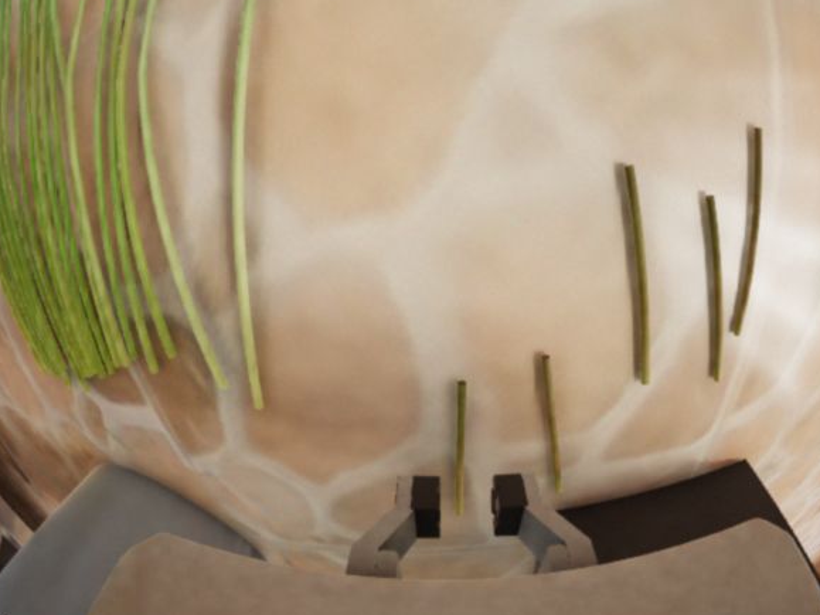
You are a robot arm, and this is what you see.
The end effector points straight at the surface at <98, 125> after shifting 0.138 m left and 0.137 m up.
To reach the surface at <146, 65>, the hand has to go left.
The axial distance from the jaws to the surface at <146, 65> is 0.015 m.
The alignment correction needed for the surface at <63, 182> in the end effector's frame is 0.175 m left and 0.120 m up.
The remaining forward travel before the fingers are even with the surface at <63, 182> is 0.017 m.
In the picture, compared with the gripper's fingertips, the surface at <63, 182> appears higher.
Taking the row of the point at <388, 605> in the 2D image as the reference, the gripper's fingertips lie above it.
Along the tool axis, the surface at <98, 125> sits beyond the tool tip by 0.012 m.
